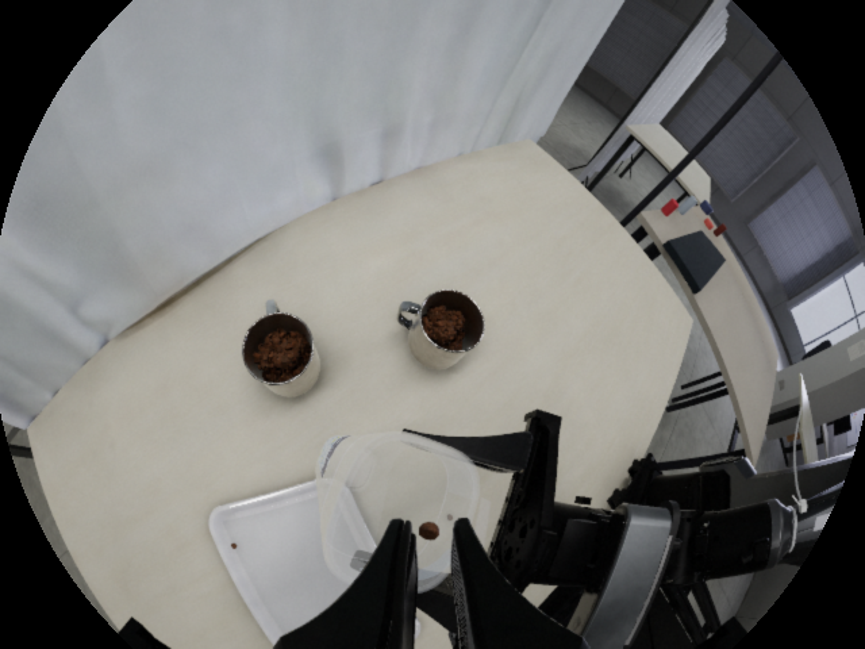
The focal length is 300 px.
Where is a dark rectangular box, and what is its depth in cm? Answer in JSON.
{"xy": [706, 260], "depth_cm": 78.6}
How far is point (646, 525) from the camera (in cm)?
8.3
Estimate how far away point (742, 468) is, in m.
0.206
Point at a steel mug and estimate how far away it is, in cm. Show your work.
Location: (443, 360)
Edges: (408, 342), (481, 310)
Apparent size = sqrt((481 - 408)^2 + (342 - 310)^2) = 80 px
Real size ≈ 10.4 cm
Distance = focal length * real size / apparent size = 300 * 10.4 / 80 = 39.0 cm
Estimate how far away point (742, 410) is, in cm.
59.4
